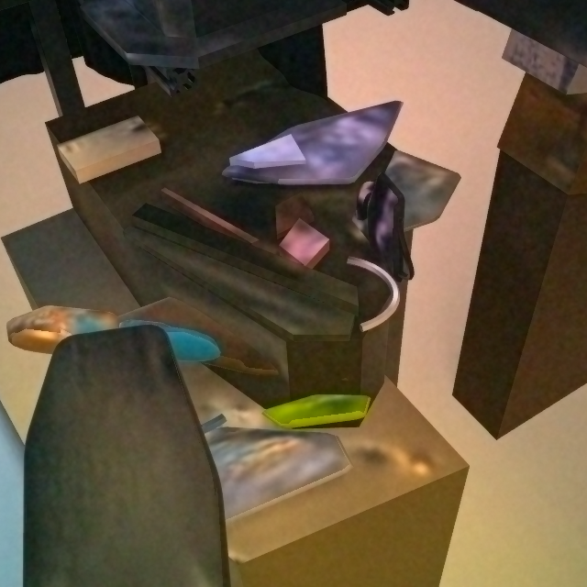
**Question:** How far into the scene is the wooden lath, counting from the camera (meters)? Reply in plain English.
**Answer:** Roughly 0.658 meters.

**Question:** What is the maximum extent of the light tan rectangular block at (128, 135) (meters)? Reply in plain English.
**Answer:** Probably 0.092 meters.

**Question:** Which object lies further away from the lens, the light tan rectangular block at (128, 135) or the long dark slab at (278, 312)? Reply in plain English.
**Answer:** The light tan rectangular block lies farther out.

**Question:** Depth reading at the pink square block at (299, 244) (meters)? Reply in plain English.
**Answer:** It's roughly 0.621 meters from the lens.

